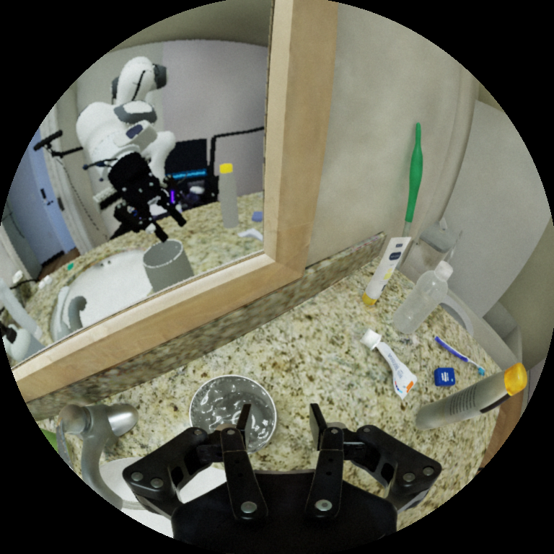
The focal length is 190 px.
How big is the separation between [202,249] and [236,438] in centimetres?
16.9

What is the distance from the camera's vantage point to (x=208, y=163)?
0.448 ft

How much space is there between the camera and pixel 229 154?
5.60 inches

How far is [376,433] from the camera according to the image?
0.073 metres

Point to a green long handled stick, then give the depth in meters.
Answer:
[417,169], 0.305 meters

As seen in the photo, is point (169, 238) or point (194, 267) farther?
point (194, 267)

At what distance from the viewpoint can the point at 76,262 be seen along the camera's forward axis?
0.103 metres

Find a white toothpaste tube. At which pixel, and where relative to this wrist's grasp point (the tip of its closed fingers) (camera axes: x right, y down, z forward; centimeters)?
[406,377], offset (22.0, 6.5, 12.2)

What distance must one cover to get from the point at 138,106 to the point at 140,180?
6.0cm

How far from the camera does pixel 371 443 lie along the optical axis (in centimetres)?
6.7

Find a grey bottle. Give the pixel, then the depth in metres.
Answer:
(454, 407), 0.134 metres

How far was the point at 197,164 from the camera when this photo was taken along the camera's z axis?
13.1 cm

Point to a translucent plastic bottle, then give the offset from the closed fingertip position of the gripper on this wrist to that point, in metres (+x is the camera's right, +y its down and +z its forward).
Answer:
(422, 294), offset (0.238, -0.079, 0.129)

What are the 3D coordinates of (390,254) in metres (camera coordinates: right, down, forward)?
(0.190, -0.038, 0.285)

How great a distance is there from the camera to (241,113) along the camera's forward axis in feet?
0.396

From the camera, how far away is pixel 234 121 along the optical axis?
0.123 meters

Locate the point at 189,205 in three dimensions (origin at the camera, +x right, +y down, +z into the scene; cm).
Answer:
(-7.7, -6.3, 15.1)

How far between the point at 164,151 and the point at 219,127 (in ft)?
0.159

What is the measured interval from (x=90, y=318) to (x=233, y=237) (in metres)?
0.189

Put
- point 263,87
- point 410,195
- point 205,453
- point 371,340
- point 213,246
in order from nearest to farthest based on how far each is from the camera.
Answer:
point 205,453 < point 263,87 < point 213,246 < point 371,340 < point 410,195

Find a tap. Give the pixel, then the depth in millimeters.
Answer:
(121, 423), 160 millimeters

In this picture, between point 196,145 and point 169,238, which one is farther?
point 169,238
